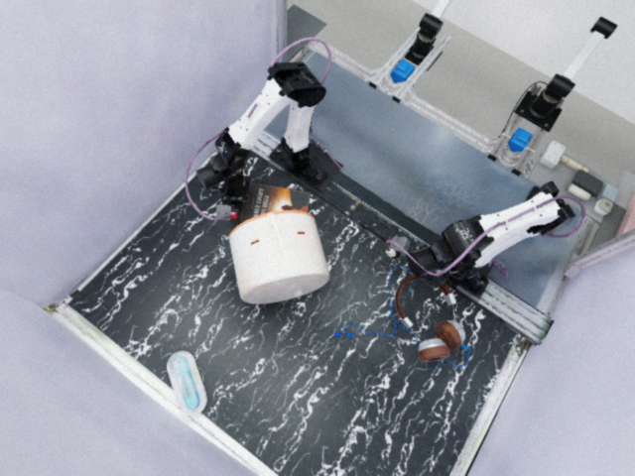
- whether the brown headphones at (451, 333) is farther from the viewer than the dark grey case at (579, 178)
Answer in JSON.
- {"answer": false}
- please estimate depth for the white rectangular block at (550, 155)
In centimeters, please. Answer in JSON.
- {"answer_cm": 142.0}
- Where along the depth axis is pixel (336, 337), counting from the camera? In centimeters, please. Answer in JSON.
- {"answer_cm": 115.0}
